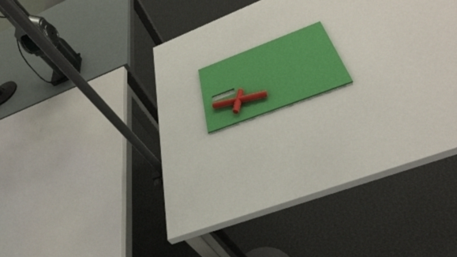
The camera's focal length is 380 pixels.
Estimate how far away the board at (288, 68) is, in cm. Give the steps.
Real size ≈ 29.9 cm
Endpoints: (202, 99), (336, 51)
Size in the image = √((336 - 202)² + (99 - 51)²) = 142 px
Distance = focal length × real size / size in the image = 380 × 29.9 / 142 = 80.0 cm
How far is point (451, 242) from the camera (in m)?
1.157
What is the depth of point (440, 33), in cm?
71.2
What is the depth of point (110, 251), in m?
0.717
